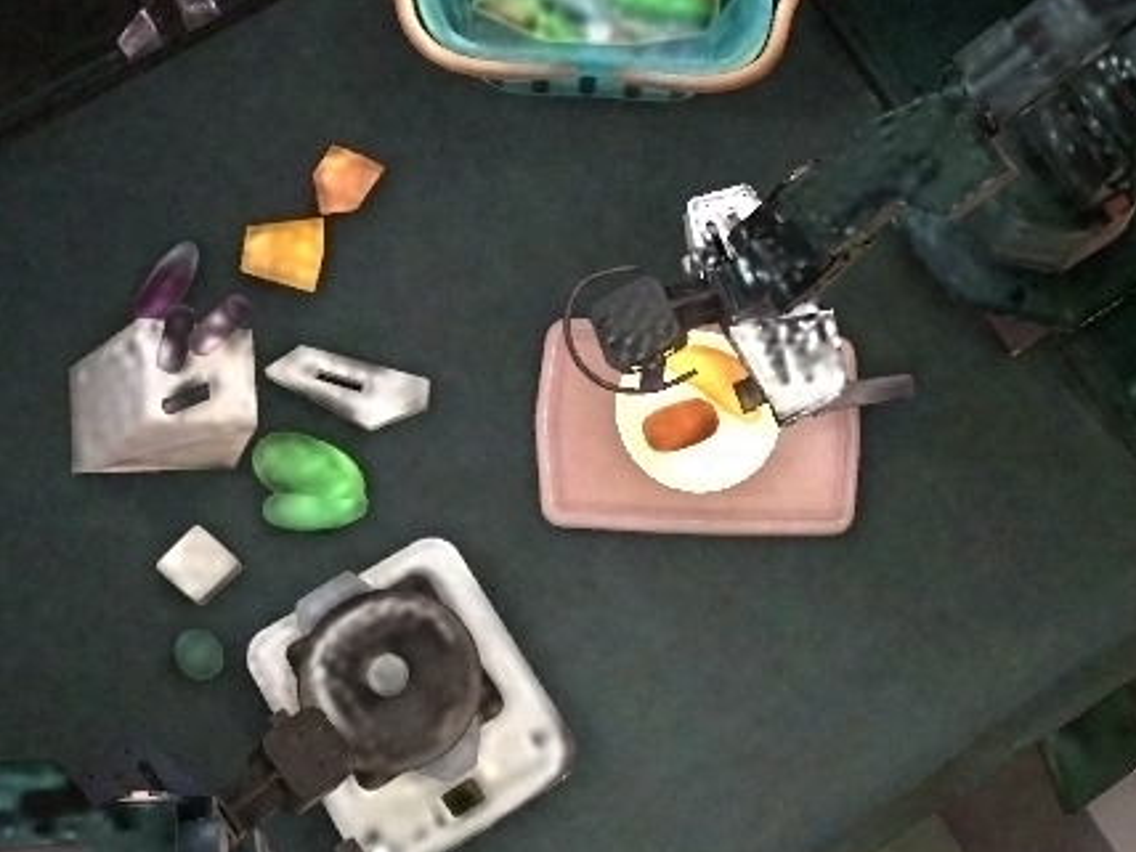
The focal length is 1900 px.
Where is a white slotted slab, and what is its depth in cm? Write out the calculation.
Position in the image: (375, 407)
Edges: (265, 368), (424, 410)
Span in pixels = √((424 − 265)² + (410 − 368)²) = 164 px
Real span ≈ 11.4 cm
Distance from the camera = focal length × real span / span in pixels = 1900 × 11.4 / 164 = 132.1 cm
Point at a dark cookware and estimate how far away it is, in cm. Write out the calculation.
Position in the image: (391, 670)
Edges: (334, 613), (452, 742)
Span in pixels = √((452 − 334)² + (742 − 613)²) = 175 px
Real span ≈ 11.1 cm
Distance from the camera = focal length × real span / span in pixels = 1900 × 11.1 / 175 = 120.5 cm
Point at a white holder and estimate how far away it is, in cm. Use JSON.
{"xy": [160, 433], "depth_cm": 124.3}
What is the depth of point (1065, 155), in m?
1.26
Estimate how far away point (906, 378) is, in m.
1.31
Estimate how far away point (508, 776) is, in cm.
122.7
